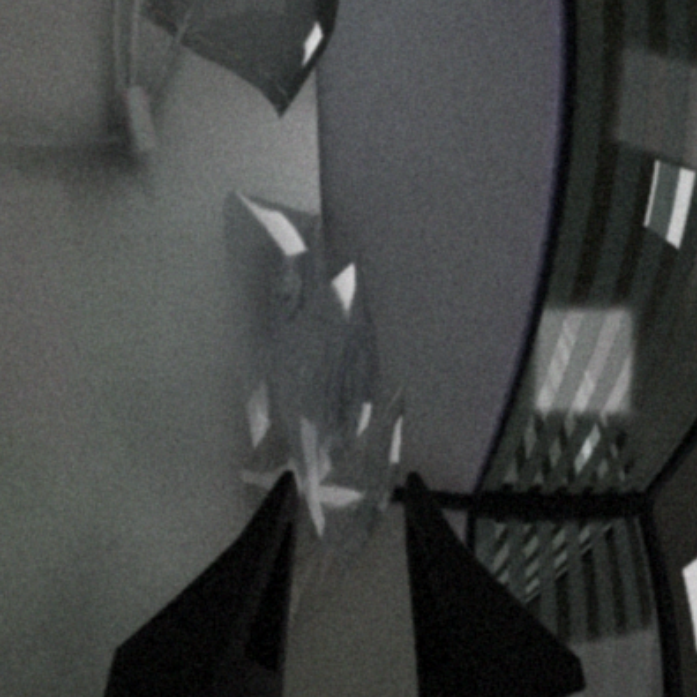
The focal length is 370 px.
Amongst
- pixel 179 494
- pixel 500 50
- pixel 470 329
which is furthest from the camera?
pixel 470 329

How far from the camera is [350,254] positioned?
0.21 meters

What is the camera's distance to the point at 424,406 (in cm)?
26.9

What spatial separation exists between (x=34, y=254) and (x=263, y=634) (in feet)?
0.36

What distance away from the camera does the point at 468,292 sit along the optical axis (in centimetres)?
20.9

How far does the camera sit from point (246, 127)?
11.0 centimetres

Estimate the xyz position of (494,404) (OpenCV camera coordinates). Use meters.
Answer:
(0.107, 0.043, 0.253)

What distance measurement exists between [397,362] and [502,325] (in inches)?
2.97

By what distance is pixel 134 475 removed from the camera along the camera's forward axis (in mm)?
83

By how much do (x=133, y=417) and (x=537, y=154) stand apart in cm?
20.6

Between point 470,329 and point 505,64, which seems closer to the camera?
point 505,64

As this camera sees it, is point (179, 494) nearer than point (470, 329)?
Yes

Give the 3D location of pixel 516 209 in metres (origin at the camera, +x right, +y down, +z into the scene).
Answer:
(0.091, -0.074, 0.174)

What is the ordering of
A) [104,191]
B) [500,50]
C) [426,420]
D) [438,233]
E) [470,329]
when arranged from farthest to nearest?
[426,420], [470,329], [438,233], [500,50], [104,191]

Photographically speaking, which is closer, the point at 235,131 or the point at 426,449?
the point at 235,131

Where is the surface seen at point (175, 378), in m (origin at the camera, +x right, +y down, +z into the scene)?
(-0.050, 0.009, 0.099)

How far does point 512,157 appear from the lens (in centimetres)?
15.9

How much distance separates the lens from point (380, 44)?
141 millimetres

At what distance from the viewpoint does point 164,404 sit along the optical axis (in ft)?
0.31

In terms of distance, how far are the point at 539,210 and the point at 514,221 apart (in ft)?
0.05

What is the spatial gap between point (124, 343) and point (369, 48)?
17.8 centimetres

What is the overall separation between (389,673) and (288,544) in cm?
22.1

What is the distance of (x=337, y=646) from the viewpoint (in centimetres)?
22.2
